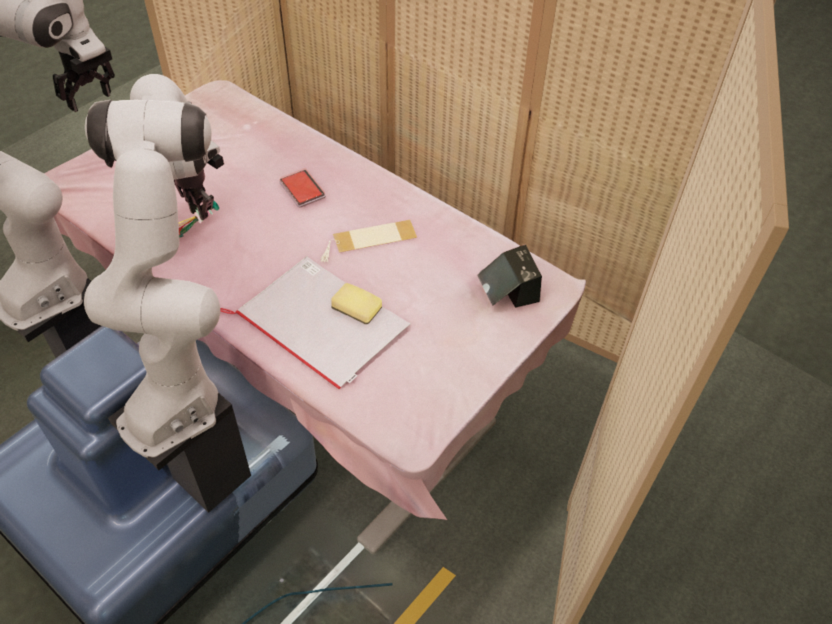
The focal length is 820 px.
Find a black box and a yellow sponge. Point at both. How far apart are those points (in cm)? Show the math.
Black box: pixel (523, 274), depth ~ 199.5 cm
Yellow sponge: pixel (347, 303), depth ~ 198.7 cm
Difference in the image plane ~ 43.5 cm
Depth difference = 199.5 - 198.7 = 0.8 cm
Straight-line distance = sqrt(difference in the image plane**2 + depth difference**2) = sqrt(43.5**2 + 0.8**2) = 43.5 cm
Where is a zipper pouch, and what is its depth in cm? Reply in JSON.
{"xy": [283, 303], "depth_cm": 202.7}
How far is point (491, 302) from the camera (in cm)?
201.0
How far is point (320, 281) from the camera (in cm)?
207.5
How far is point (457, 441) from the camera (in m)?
1.85
